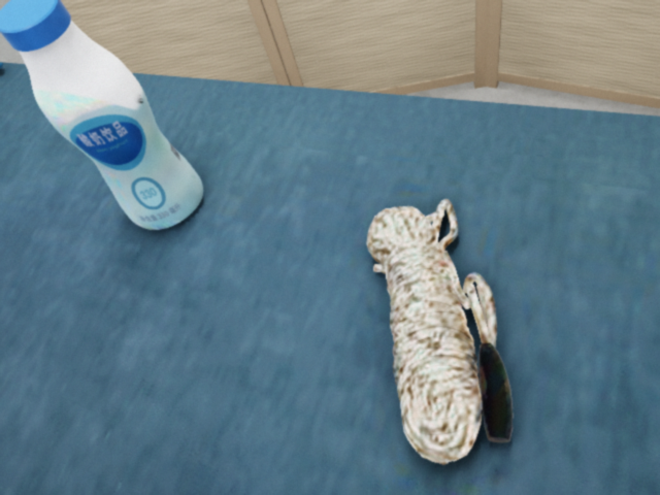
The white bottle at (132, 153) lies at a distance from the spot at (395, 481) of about 10.9 in.
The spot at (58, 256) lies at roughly 18.5 in from the camera.
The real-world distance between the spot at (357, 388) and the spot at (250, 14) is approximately 43.9 in.
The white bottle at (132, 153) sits 15.5 in from the camera.
